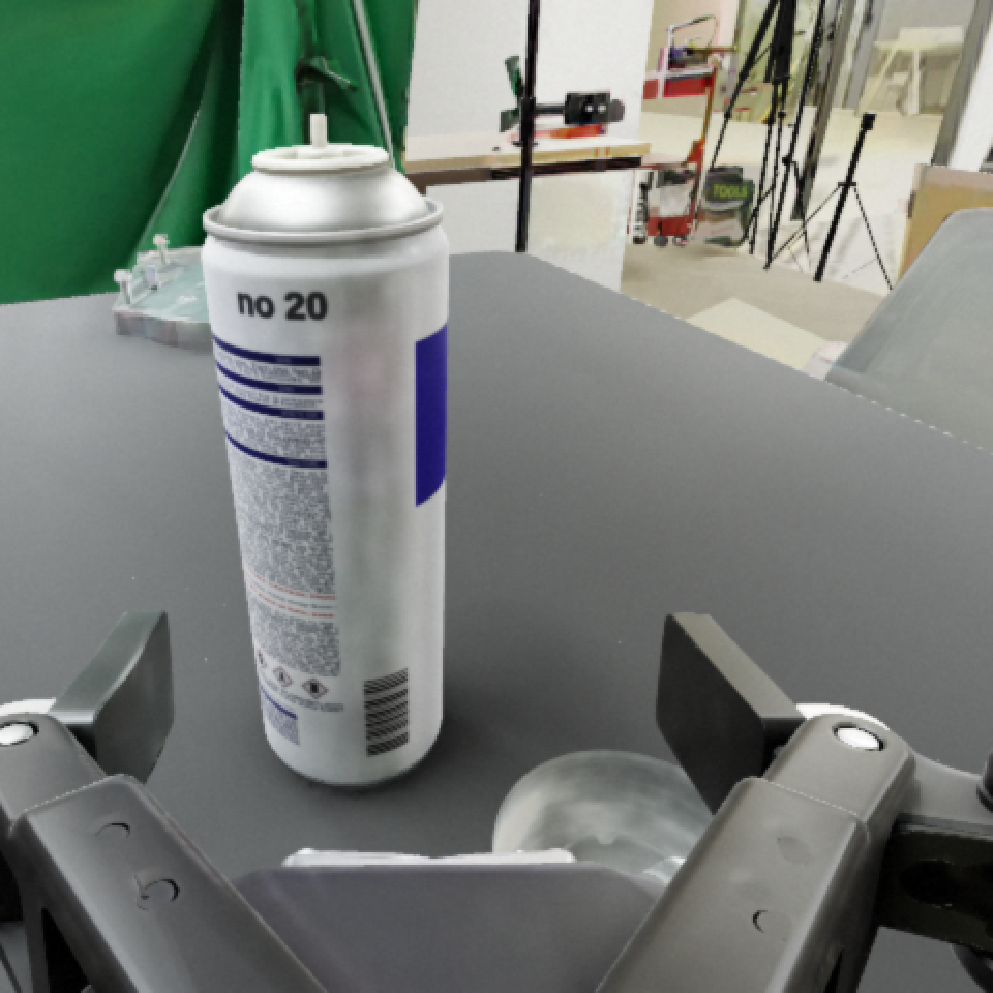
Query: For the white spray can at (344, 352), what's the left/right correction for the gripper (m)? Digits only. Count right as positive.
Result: -0.013
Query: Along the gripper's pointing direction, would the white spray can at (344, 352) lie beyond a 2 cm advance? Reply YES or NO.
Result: YES.
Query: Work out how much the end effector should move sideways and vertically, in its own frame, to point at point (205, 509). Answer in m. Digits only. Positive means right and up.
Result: [-0.093, -0.049]
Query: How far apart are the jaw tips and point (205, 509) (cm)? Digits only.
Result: 26.9
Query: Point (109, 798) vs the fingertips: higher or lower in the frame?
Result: Lower.
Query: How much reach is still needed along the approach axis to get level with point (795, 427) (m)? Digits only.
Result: 0.322
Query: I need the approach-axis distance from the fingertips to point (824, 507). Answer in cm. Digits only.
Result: 23.3
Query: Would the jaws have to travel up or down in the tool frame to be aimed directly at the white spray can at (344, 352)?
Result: up
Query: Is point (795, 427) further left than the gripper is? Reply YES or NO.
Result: NO.
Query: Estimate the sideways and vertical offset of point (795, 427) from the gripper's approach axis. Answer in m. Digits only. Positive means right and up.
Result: [0.238, -0.021]
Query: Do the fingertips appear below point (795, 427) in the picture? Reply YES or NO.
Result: YES.
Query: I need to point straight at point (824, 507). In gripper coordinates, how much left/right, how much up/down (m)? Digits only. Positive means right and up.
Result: [0.211, -0.044]
